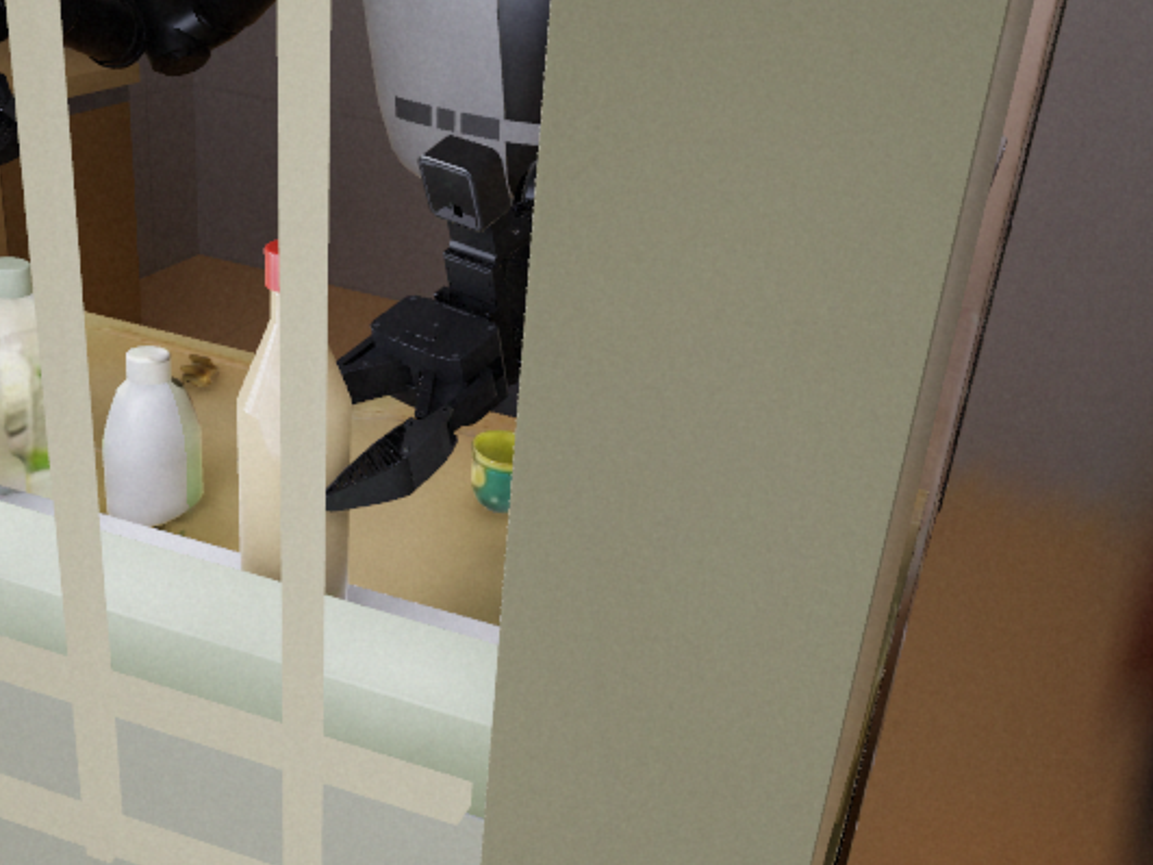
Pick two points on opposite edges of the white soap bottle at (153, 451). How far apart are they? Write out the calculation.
Physical size ≈ 8.5 cm
Edges: (102, 454), (201, 450)
Size in the image = sqrt((201 - 102)^2 + (454 - 450)^2) = 99 px
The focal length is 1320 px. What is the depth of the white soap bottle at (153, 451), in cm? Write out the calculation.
Distance from the camera = focal length * physical size / size in the image = 1320 * 8.5 / 99 = 113.3 cm
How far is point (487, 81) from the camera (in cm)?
143.0
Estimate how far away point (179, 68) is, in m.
1.668
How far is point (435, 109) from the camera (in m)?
1.464
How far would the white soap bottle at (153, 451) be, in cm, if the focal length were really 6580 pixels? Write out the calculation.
Distance from the camera = focal length * physical size / size in the image = 6580 * 8.5 / 99 = 564.9 cm
